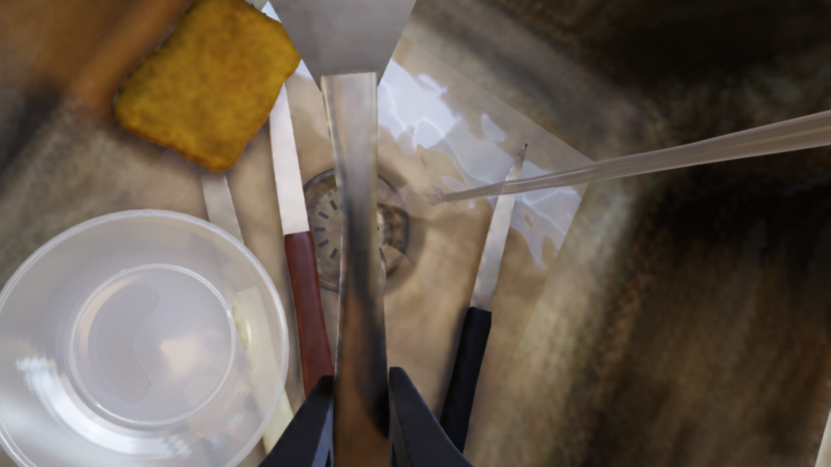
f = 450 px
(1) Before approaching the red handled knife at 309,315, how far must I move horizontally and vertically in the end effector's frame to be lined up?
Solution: 2.9 centimetres to the left and 6.0 centimetres down
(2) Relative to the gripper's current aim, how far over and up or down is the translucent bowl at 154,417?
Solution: 10.1 centimetres to the left and 9.6 centimetres down
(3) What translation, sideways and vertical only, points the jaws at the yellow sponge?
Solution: 6.7 centimetres to the left and 4.5 centimetres up
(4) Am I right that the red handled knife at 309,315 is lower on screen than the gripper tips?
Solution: no
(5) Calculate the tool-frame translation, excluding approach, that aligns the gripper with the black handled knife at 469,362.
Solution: 5.7 centimetres to the right and 9.6 centimetres down
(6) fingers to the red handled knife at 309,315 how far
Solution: about 13.1 centimetres
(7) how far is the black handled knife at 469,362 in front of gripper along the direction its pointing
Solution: about 11.8 centimetres
